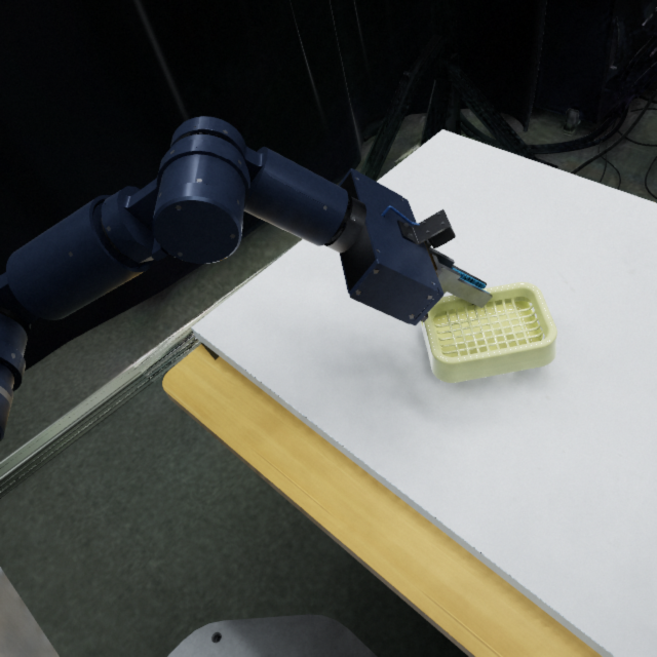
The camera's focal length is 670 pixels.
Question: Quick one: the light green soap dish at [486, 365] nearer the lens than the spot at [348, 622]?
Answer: Yes

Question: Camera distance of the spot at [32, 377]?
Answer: 1.76 m

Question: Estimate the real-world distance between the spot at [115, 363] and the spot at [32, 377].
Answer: 0.23 m

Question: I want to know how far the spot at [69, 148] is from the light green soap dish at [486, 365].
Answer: 1.29 m

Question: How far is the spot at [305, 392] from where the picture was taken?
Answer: 0.74 m

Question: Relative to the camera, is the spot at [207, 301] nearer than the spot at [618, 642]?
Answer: No

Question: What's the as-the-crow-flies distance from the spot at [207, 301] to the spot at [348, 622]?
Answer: 0.95 m

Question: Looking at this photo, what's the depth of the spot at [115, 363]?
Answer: 1.74 m

